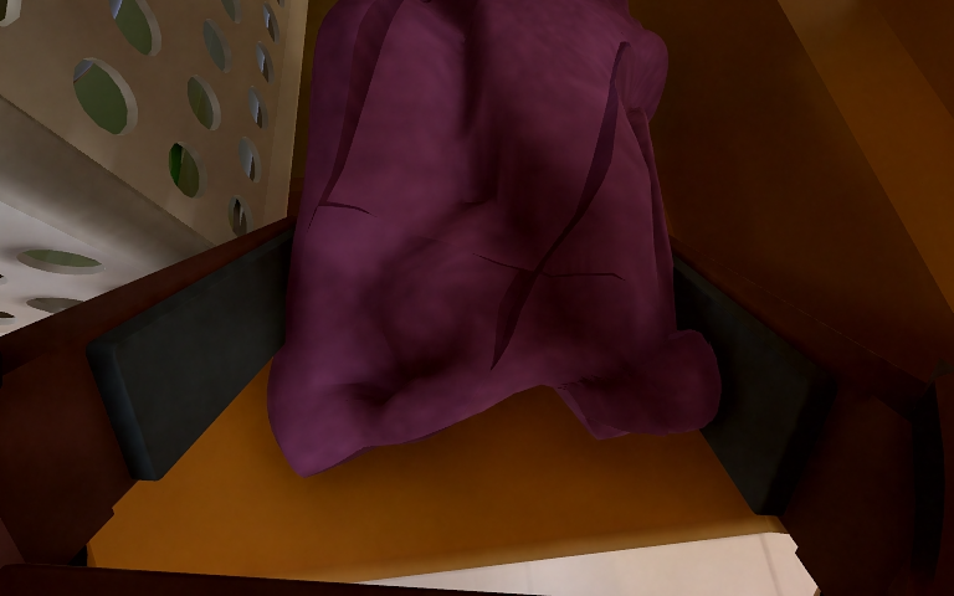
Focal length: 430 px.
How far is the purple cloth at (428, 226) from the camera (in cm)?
7.7
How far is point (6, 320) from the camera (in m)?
0.092
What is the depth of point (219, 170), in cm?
8.8
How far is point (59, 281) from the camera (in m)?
0.076
